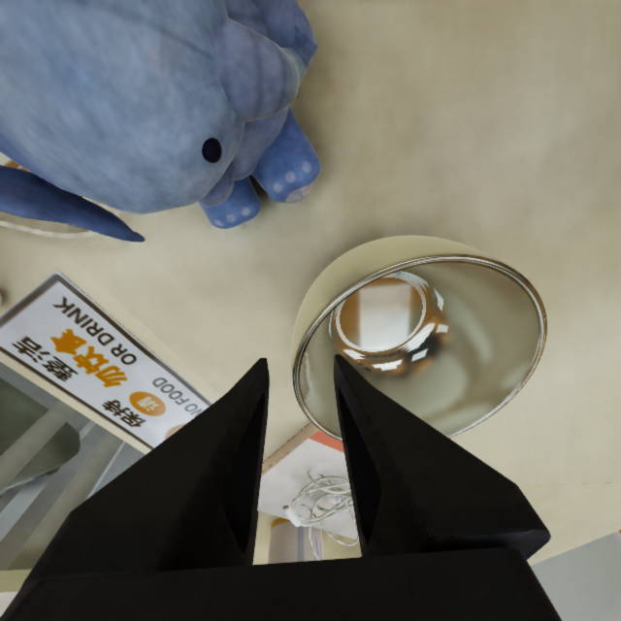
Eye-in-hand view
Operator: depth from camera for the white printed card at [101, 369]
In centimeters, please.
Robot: 17.9 cm.
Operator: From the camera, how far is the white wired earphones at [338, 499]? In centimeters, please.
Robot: 23.8 cm.
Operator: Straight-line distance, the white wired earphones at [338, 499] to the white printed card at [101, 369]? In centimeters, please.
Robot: 23.6 cm.
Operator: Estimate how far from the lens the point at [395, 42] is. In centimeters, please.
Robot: 10.4 cm.
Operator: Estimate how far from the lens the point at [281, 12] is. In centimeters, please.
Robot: 6.6 cm.
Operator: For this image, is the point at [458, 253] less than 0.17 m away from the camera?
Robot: Yep.
